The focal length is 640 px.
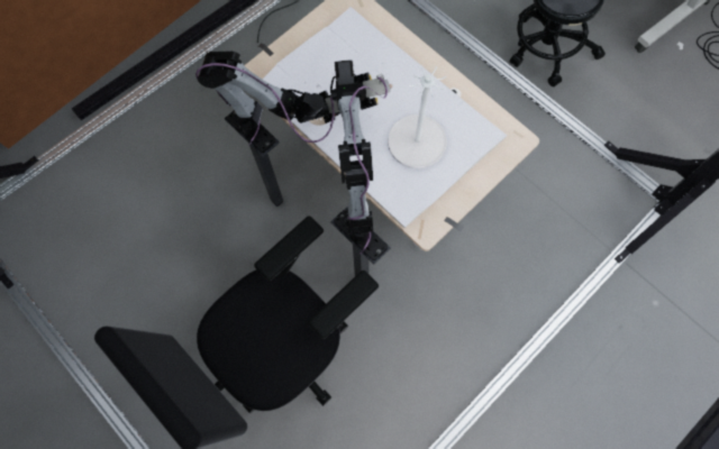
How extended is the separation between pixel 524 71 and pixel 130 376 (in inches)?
91.38

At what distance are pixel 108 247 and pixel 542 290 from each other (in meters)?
1.96

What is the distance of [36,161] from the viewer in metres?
3.04

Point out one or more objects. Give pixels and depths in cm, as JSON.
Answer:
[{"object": "white utensil stand", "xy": [426, 135], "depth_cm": 228.1}]

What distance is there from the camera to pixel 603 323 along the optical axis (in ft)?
8.93

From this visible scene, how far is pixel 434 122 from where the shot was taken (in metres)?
2.30

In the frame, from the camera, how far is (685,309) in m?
2.73

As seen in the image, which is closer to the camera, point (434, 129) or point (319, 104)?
point (319, 104)

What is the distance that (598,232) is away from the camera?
2.85 metres

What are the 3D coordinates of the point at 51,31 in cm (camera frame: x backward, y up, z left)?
(-279.6, 84.8, 135.7)

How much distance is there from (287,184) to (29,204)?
1.22m

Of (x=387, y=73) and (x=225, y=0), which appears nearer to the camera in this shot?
(x=387, y=73)

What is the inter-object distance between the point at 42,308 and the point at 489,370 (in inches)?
78.16

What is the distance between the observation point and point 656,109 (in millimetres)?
3038

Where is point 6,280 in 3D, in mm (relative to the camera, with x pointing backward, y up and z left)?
(-2846, -249, 1583)

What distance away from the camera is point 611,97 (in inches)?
120.80

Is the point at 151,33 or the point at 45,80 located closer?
the point at 45,80

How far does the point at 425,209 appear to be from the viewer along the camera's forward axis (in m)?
2.21
